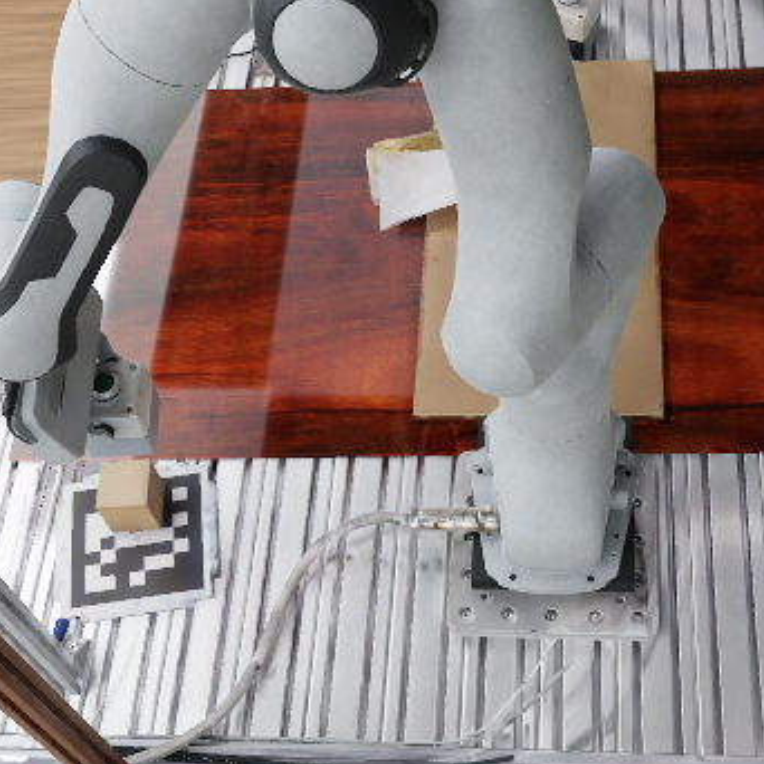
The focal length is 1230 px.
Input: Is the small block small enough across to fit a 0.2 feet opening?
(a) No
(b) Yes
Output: (a) No
